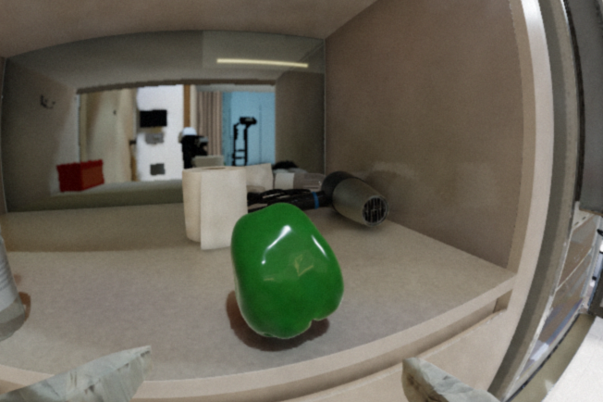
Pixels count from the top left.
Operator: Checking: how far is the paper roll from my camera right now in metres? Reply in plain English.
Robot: The picture puts the paper roll at a depth of 0.34 m.
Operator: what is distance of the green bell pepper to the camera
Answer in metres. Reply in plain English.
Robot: The camera sees the green bell pepper at a depth of 0.15 m.
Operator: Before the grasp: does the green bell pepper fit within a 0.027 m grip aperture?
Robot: no
